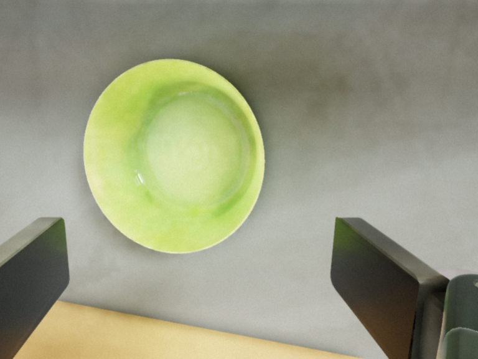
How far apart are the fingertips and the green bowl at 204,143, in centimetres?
approx. 14.5 centimetres

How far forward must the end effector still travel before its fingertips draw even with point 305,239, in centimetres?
approx. 12.1 centimetres

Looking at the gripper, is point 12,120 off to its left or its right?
left

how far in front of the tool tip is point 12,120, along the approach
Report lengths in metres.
approx. 0.196 metres

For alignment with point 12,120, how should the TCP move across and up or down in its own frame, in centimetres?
left 16.3 centimetres, then up 2.7 centimetres

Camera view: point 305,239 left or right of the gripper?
right

